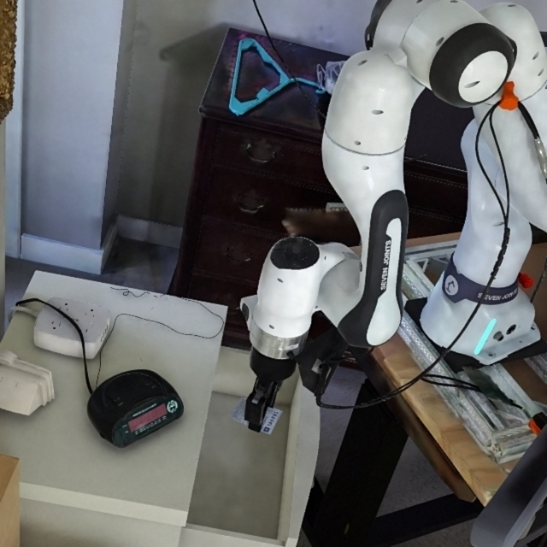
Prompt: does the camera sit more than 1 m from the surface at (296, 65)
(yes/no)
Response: Yes

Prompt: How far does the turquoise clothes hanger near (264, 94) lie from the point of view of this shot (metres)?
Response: 2.05 m, roughly.

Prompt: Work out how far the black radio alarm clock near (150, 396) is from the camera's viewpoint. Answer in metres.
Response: The black radio alarm clock near (150, 396) sits about 1.32 m away.

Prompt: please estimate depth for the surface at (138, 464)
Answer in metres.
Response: Depth: 1.28 m.

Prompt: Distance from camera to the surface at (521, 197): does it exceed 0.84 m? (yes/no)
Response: Yes

